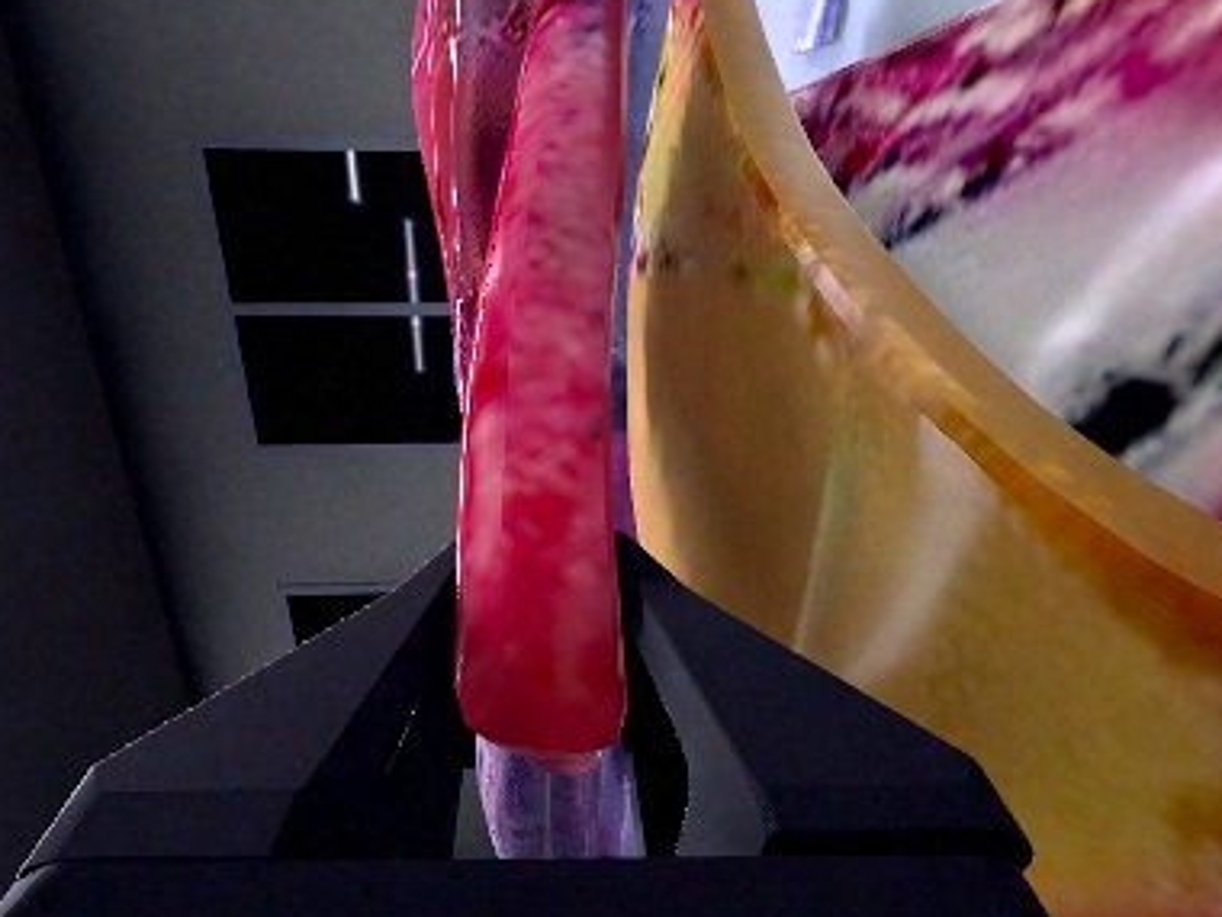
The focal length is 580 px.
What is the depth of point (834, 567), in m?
0.127
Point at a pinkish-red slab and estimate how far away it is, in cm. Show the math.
Location: (525, 361)
Opposite edges: (470, 347), (611, 347)
Size in the image = 611 - 470 = 141 px
Actual size ≈ 2.4 cm
Depth = focal length · actual size / size in the image = 580 · 2.4 / 141 = 9.9 cm
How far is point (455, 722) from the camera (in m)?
0.097
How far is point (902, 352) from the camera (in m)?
0.103
